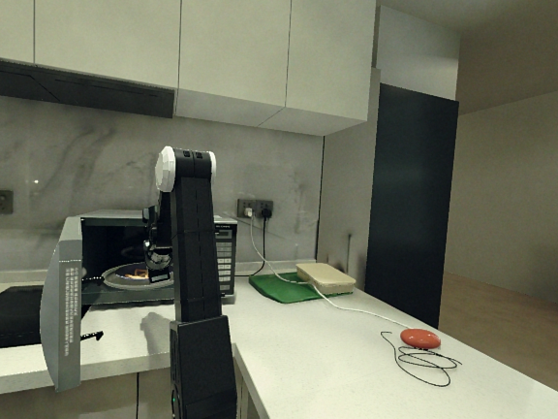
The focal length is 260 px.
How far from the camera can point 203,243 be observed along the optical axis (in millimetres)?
341

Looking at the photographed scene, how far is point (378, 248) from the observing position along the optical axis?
223.6 cm

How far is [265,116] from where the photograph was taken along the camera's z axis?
1.093m

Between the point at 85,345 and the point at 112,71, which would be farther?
the point at 112,71

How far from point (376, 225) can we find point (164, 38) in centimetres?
194.3

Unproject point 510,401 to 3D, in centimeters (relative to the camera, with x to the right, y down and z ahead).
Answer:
(44.8, 37.5, 55.8)

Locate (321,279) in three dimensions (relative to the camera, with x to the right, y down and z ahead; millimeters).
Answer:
(157, 274, 1041)

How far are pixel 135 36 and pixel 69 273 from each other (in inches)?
28.48

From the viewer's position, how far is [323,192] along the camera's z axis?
6.483ft

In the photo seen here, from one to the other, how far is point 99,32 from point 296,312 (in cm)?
104.1

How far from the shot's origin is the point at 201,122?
1.150m

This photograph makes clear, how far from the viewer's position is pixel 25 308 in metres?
0.705

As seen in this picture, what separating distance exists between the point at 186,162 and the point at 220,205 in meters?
0.875

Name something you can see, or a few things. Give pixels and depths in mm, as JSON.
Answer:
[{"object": "cream box", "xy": [314, 272], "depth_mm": 1139}, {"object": "red mouse", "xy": [429, 340], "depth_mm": 715}, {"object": "green cutting board", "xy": [292, 295], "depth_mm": 984}]

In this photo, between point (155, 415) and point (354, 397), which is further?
point (155, 415)

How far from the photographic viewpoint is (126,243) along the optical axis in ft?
3.341

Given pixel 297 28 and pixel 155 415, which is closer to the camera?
pixel 155 415

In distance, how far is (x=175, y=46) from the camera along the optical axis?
31.34 inches
